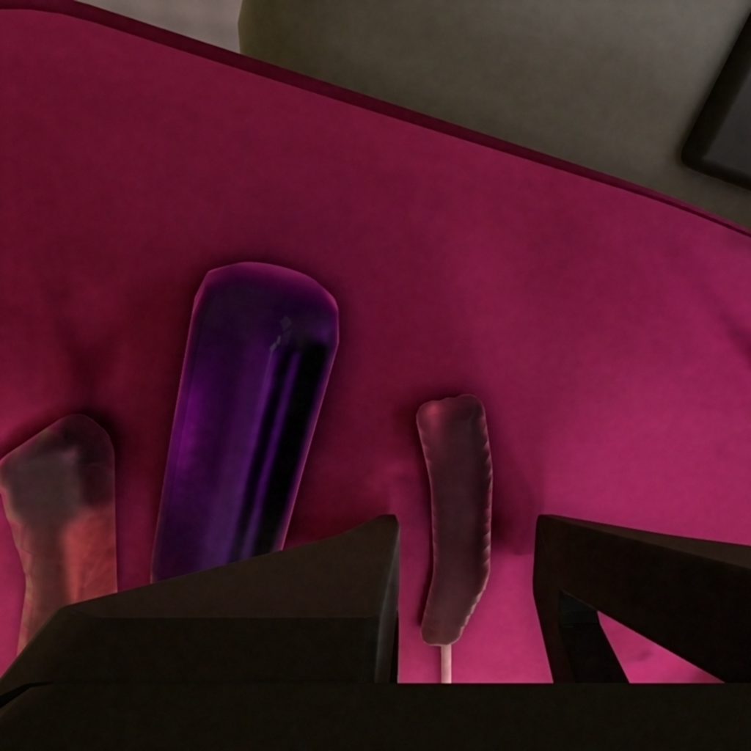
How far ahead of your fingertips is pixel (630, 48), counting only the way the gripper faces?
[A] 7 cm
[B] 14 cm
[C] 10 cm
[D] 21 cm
[C] 10 cm
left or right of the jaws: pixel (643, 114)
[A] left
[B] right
[B] right
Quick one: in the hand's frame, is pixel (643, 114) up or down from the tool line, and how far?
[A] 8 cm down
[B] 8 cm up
[B] 8 cm up
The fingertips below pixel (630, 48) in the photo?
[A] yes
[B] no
[A] yes
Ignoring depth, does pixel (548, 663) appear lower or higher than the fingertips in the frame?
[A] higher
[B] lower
[B] lower
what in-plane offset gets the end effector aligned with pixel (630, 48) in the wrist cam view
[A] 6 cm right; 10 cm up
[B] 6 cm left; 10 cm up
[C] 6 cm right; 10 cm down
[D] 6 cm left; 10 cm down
[A] 6 cm right; 10 cm up
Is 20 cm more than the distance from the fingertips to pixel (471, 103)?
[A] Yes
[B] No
[A] Yes
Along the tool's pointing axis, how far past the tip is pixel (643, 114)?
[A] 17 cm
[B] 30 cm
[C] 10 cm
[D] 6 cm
[C] 10 cm
